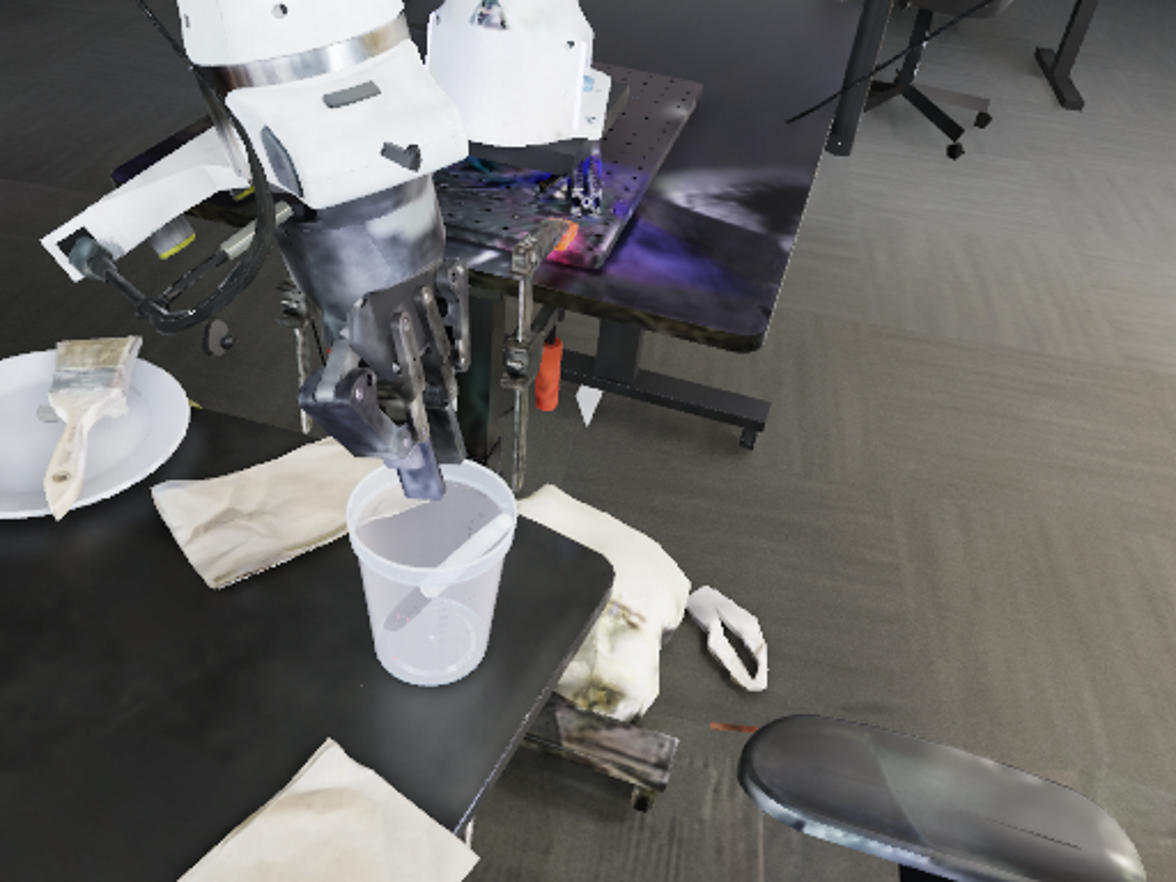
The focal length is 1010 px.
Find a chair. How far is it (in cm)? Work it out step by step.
Pixel: (926, 800)
Edge pixels: (737, 759), (1145, 875)
Span in the image = √((1145 - 737)² + (875 - 759)²) = 424 px
Physical span ≈ 27.8 cm
Depth = focal length × physical span / span in the image = 1010 × 27.8 / 424 = 66.2 cm
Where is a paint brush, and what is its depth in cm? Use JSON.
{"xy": [104, 391], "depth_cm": 73.8}
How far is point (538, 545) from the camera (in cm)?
69.6
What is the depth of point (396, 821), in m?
0.523
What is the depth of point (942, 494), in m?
1.920
